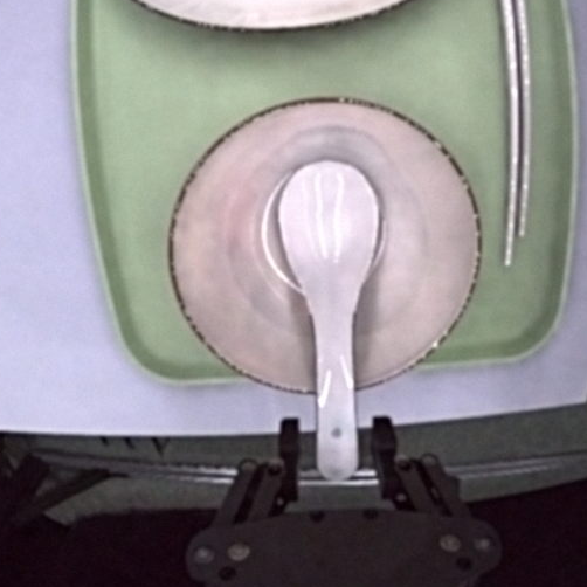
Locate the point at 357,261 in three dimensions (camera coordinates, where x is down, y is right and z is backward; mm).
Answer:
(-15, 29, -175)

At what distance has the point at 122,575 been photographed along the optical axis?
2.602 ft

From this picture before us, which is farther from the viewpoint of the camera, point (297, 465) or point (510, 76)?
point (510, 76)

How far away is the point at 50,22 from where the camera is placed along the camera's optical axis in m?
0.163

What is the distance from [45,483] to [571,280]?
1.688 meters

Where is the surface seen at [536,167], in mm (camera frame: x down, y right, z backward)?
(-74, 130, -177)

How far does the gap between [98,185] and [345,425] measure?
173 millimetres

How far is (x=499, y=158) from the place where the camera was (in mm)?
178

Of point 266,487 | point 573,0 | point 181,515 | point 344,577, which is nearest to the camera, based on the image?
point 344,577

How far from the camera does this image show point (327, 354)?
0.153 metres

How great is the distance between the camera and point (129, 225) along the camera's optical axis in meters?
0.199

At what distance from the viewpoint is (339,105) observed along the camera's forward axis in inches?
4.68

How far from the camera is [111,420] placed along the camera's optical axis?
0.808 ft

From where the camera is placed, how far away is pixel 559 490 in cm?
88.6

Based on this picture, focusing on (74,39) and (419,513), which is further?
(74,39)

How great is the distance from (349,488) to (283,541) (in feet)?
3.720

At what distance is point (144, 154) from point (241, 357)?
120 millimetres

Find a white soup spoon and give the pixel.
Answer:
(345, 226)

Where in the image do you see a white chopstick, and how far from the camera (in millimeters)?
(512,178), 176 millimeters
